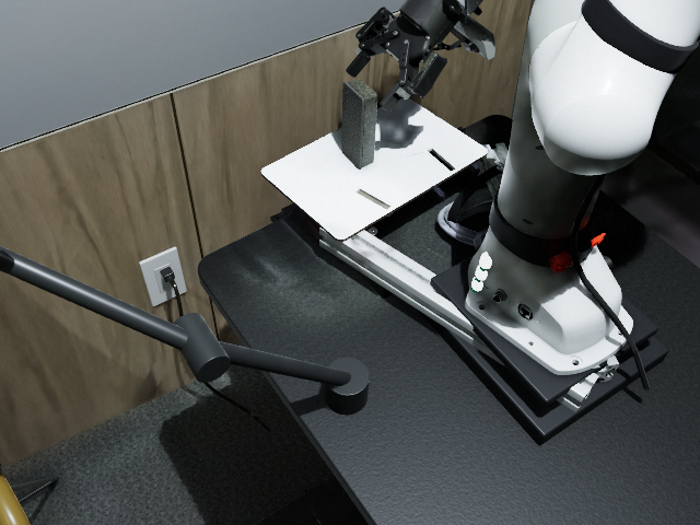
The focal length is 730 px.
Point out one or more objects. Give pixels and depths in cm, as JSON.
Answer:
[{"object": "rectangular block", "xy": [363, 109], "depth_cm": 104.1}]

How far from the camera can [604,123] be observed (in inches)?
24.96

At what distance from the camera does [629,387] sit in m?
0.968

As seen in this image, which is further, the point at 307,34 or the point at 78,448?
the point at 78,448

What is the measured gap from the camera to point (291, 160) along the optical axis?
1.140 m

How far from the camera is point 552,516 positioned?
0.853 metres

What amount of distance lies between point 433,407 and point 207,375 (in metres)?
0.356

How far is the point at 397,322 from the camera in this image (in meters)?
1.026

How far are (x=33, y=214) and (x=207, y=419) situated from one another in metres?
0.795

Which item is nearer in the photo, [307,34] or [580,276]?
[580,276]

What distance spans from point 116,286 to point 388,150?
72.9 centimetres

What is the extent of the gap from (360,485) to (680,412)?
42.6 centimetres

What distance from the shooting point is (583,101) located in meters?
0.635

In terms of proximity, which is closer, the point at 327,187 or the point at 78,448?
the point at 327,187

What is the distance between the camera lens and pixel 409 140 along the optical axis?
1166mm

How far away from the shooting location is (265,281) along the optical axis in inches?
41.95

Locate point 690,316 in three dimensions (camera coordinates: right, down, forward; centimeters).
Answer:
(48.5, 7.7, 104.7)

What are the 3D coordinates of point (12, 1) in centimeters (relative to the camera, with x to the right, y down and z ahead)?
(-48.4, -37.4, 105.3)
